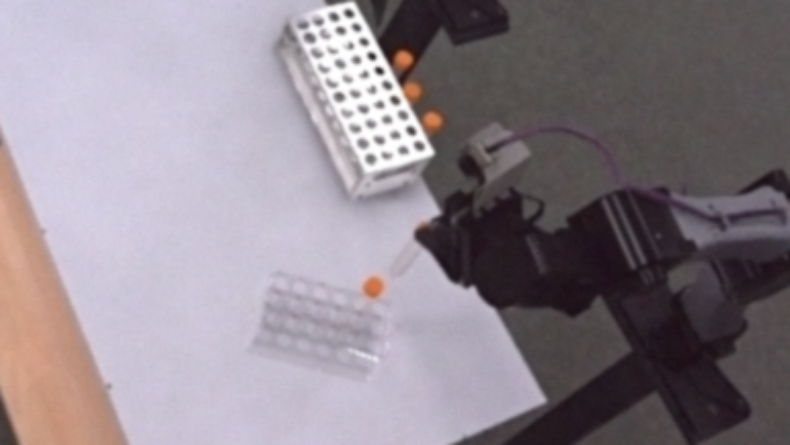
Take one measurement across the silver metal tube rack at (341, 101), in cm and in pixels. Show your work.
True size ≈ 25.8 cm
Edges: (309, 10), (395, 188)
Size in the image = √((395 − 309)² + (188 − 10)²) = 198 px
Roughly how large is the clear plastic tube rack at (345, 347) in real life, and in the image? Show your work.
True size ≈ 16.5 cm
Edges: (250, 308), (389, 345)
Size in the image = √((389 − 250)² + (345 − 308)²) = 144 px
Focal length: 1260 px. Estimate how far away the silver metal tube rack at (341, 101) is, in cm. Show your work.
Distance = focal length × true size / size in the image = 1260 × 25.8 / 198 = 164.2 cm
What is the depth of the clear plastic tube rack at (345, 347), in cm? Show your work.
Distance = focal length × true size / size in the image = 1260 × 16.5 / 144 = 144.4 cm
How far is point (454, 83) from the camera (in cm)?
262.1
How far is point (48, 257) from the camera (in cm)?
147.0
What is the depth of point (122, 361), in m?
1.410
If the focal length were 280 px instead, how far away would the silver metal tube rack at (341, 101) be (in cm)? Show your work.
Distance = focal length × true size / size in the image = 280 × 25.8 / 198 = 36.5 cm
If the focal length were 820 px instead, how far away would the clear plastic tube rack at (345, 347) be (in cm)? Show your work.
Distance = focal length × true size / size in the image = 820 × 16.5 / 144 = 94.0 cm
